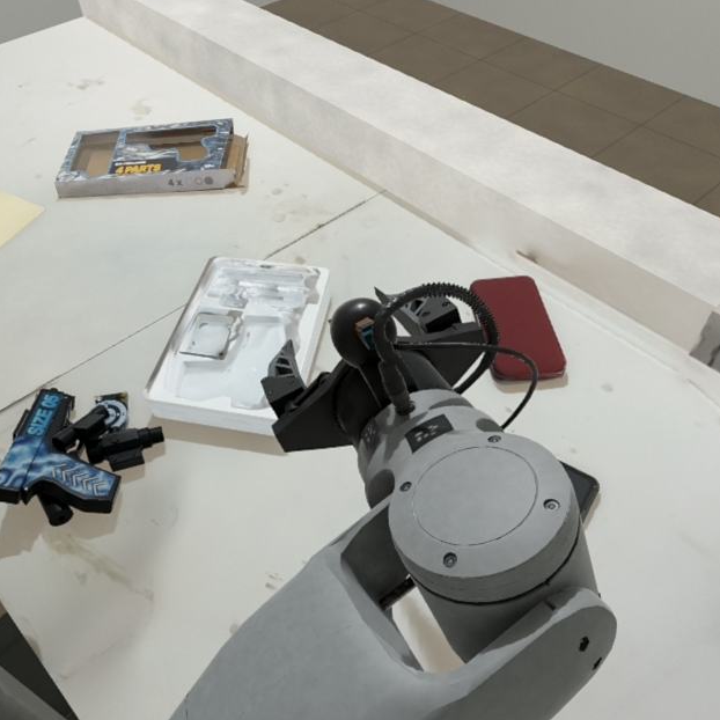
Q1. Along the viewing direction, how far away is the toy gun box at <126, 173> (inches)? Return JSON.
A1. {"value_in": 38.2}

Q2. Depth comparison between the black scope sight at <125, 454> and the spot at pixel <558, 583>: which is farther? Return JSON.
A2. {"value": "black scope sight at <125, 454>"}

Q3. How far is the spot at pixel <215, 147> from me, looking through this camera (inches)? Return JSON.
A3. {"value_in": 39.7}

